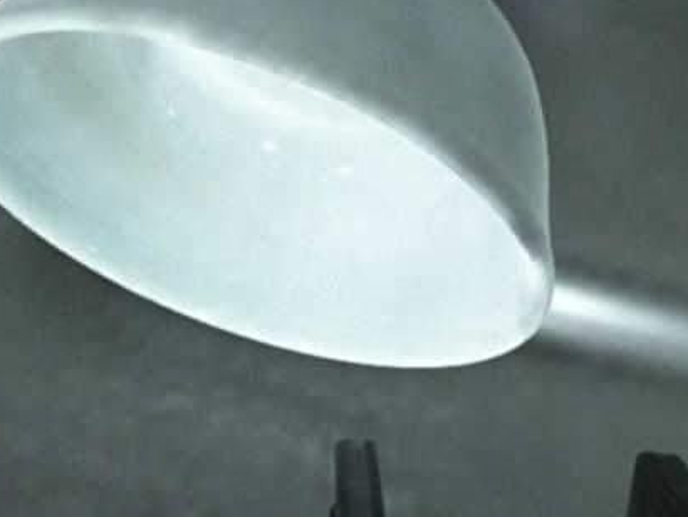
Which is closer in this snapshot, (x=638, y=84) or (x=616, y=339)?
(x=638, y=84)

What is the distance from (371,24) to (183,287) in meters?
0.11

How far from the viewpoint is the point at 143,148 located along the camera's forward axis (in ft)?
0.79

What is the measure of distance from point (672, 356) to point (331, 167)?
11.1 centimetres

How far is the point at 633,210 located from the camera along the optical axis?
0.825 feet

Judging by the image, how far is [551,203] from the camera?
0.845 ft

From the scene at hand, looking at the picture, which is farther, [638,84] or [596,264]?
[596,264]

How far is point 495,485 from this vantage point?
274 millimetres

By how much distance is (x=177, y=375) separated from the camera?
11.01 inches

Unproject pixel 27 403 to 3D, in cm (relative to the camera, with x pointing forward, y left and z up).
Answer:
(27.5, 8.5, -3.9)

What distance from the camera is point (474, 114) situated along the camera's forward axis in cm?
15.7

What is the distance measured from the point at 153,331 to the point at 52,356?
1.10 inches

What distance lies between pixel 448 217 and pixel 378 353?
0.03 meters

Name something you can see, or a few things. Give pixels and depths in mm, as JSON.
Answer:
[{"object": "white bowl", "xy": [205, 91], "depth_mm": 241}]

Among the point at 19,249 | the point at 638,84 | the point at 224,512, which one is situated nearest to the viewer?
the point at 638,84

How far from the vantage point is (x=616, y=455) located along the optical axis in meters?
0.28

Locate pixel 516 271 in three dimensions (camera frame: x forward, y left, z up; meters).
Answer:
(0.196, -0.032, -0.002)

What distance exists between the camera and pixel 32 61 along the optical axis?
0.20 m
